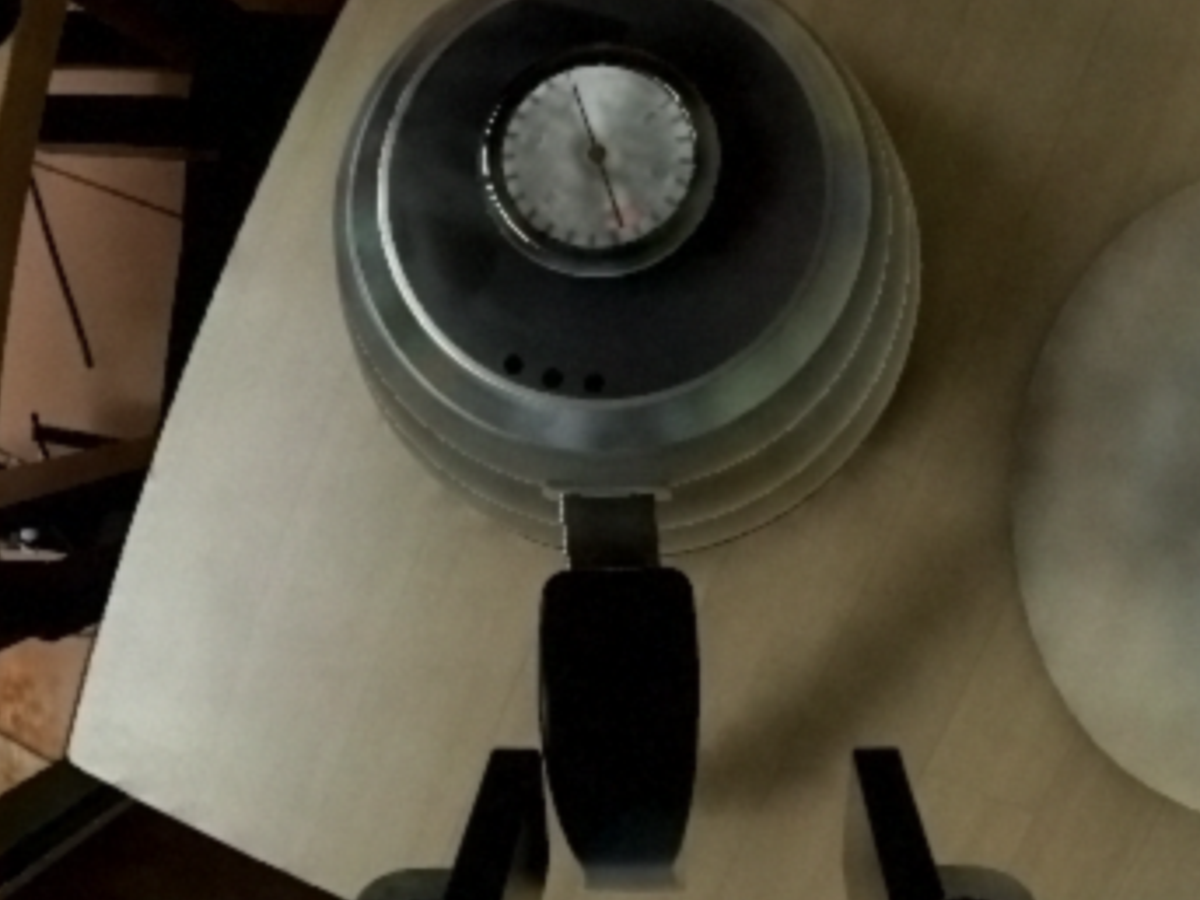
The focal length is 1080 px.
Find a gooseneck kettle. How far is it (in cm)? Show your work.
Pixel: (593, 614)
Endpoints: (350, 332), (874, 108)
Apparent size = √((874 − 350)² + (332 − 108)²) = 570 px
True size ≈ 9.4 cm
Depth = focal length × true size ÷ apparent size = 1080 × 9.4 ÷ 570 = 17.8 cm
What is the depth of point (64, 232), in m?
1.123
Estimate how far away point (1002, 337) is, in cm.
26.5
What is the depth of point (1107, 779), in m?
0.279
